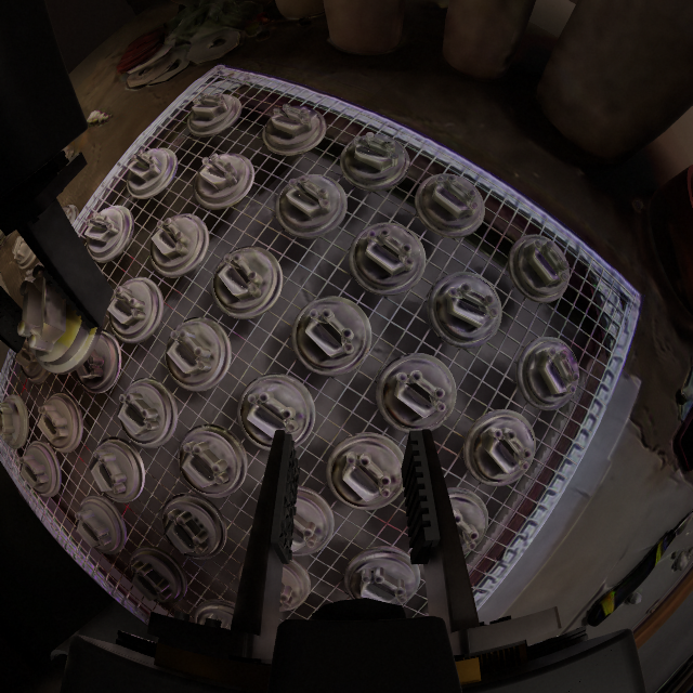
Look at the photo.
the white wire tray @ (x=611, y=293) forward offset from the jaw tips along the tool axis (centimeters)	18.2
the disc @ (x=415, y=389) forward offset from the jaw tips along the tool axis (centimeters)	12.2
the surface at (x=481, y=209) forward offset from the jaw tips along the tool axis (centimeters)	22.4
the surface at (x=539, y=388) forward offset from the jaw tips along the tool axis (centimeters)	11.3
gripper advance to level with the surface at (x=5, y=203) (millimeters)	12
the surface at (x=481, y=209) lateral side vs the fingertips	right
